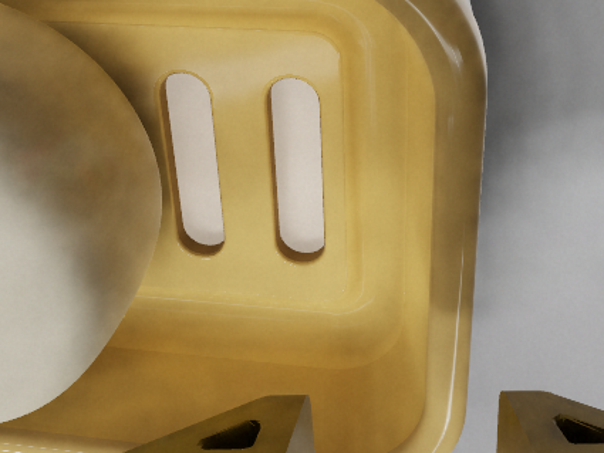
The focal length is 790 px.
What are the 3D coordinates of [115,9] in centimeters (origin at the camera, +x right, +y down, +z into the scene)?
(-2.9, -3.5, 12.3)

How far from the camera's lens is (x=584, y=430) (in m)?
0.08

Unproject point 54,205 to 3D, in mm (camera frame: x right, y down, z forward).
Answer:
(-32, -3, 104)

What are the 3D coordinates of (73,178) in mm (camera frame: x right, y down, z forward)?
(-30, -7, 107)

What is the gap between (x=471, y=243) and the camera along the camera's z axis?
0.10 meters

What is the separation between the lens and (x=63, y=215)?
105 millimetres

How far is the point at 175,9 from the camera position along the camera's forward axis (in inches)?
4.76

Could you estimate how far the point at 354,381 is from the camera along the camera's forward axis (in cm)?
14.3

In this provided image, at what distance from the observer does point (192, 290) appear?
150 millimetres

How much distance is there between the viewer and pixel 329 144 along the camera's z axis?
12.6 cm

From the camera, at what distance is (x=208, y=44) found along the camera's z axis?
0.12m

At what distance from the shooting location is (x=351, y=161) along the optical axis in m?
0.13
